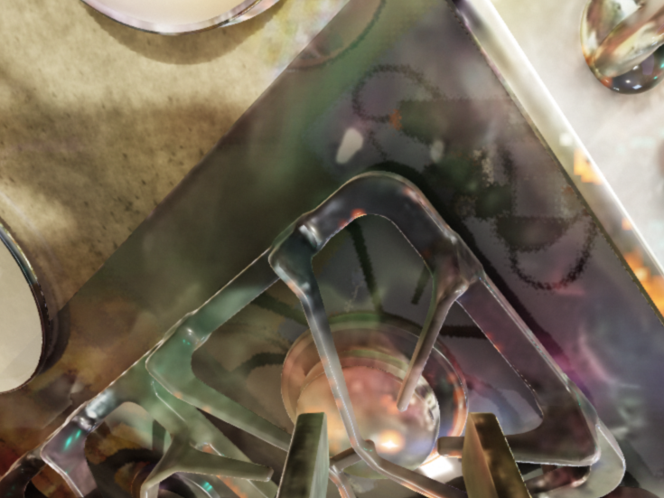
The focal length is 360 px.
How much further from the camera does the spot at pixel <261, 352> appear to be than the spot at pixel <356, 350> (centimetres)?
3.7 centimeters

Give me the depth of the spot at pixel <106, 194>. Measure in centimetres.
24.3 centimeters

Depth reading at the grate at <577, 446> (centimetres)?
15.4 centimeters

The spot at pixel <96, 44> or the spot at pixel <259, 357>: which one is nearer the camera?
The spot at pixel <96, 44>

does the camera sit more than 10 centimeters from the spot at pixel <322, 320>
Yep

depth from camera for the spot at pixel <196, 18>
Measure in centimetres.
16.0 centimeters

